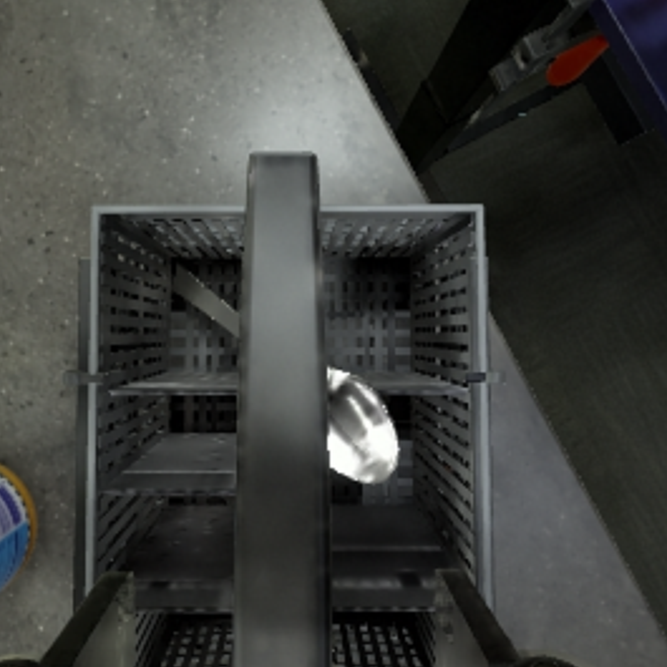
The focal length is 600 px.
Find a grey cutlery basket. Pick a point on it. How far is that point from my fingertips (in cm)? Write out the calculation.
Where the fingertips would meet: at (285, 601), depth ≈ 13.4 cm
Grey cutlery basket: at (290, 572), depth ≈ 12.1 cm
Forward = object depth − fingertip depth = 12.1 − 13.4 = -1.3 cm
Right of the fingertips ≈ 0.1 cm
Down from the fingertips ≈ -1.3 cm
Straight-line distance = √(forward² + right² + down²) = √((-1.3)² + 0.1² + (-1.3)²) = 1.8 cm
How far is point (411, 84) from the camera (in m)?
1.328
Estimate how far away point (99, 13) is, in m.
0.349
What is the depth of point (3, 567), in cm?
29.0
